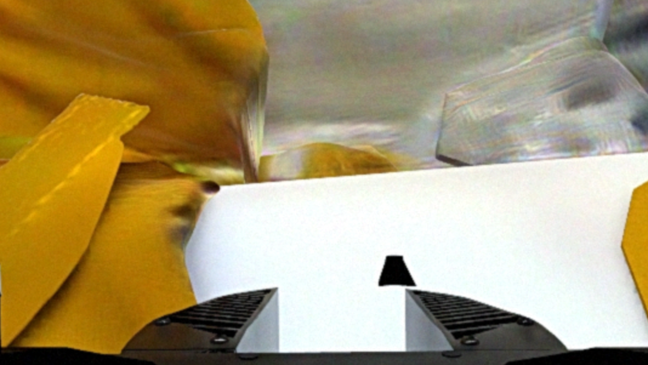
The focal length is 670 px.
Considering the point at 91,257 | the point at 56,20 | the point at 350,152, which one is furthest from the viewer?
the point at 350,152

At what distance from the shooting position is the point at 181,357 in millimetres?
82

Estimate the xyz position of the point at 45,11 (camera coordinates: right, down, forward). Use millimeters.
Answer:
(-209, -128, 499)

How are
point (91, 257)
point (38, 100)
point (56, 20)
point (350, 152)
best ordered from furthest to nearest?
point (350, 152)
point (56, 20)
point (38, 100)
point (91, 257)

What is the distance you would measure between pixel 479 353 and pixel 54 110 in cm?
37.9

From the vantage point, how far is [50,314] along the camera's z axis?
25.0cm

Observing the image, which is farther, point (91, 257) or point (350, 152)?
point (350, 152)

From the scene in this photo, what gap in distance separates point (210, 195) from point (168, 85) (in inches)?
7.48

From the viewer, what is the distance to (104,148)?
1.059 ft

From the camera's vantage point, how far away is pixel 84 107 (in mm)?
352

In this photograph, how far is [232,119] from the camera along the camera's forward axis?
19.11 inches

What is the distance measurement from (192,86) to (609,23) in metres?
0.48

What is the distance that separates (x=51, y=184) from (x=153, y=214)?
0.05 metres

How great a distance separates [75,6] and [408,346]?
1.466ft

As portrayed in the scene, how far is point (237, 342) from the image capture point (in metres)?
0.13

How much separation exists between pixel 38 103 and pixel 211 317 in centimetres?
29.8

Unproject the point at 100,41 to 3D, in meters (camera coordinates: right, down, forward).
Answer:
(-0.170, -0.107, 0.505)

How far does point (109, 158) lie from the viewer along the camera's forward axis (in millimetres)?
317

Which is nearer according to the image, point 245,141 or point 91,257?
point 91,257

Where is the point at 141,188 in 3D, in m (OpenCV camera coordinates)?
(-0.086, 0.003, 0.318)

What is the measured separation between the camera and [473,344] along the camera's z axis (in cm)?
13.3

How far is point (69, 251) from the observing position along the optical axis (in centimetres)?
26.7
